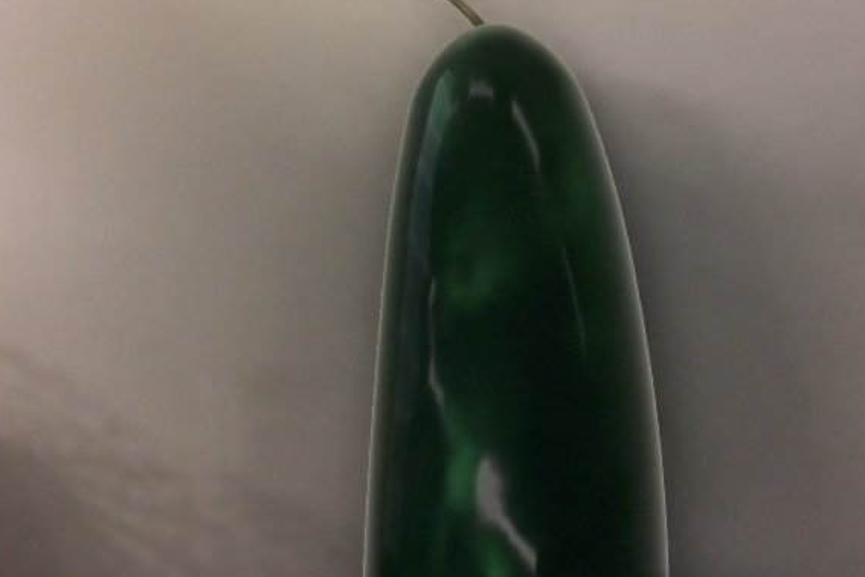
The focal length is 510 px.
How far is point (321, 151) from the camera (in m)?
0.11
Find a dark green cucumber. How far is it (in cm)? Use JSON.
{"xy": [466, 464], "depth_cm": 6.1}
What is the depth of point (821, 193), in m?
0.09
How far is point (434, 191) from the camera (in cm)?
7.1
